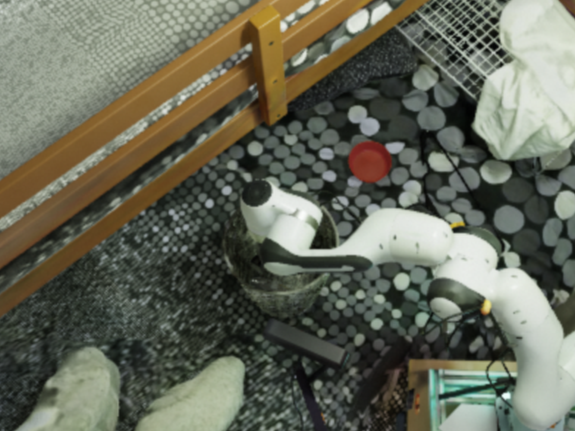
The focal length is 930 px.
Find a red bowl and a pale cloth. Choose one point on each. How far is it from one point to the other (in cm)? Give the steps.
Red bowl: pixel (376, 163), depth ≈ 263.0 cm
Pale cloth: pixel (558, 79), depth ≈ 227.8 cm
Offset across the image ≈ 49.4 cm
Depth offset = 263.0 - 227.8 = 35.2 cm
Total distance = sqrt(offset across the image^2 + depth offset^2) = sqrt(49.4^2 + 35.2^2) = 60.7 cm
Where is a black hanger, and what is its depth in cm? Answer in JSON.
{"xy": [427, 198], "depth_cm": 256.5}
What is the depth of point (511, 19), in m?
2.340
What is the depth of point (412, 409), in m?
2.324
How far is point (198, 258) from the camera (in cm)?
248.7
